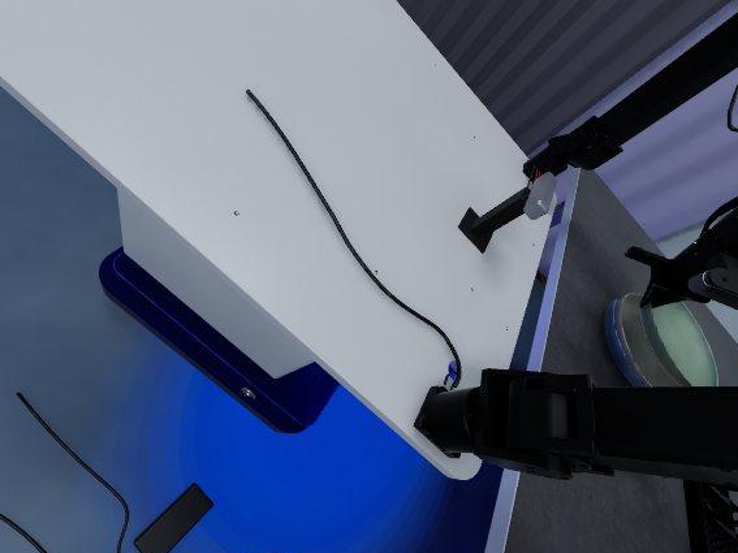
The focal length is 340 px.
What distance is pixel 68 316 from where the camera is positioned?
816 millimetres

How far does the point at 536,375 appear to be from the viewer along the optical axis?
0.302m

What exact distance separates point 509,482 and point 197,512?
0.766 meters

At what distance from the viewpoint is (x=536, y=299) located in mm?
2034

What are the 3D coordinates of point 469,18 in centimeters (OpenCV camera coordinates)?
(41.6, -106.9, 153.5)

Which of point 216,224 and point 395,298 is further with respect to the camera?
point 395,298

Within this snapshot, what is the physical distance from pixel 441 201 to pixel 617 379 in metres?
0.457

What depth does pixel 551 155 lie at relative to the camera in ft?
2.297

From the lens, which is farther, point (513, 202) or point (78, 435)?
point (78, 435)

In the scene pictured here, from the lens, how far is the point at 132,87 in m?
0.328

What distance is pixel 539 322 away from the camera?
58.9cm

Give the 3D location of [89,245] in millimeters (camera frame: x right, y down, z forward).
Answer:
(-780, -79, 909)

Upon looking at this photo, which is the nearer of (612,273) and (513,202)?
(513,202)

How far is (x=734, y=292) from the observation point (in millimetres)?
445

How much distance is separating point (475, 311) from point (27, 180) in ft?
3.933

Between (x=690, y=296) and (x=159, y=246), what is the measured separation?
3.038 feet

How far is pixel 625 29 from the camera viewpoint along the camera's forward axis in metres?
1.341
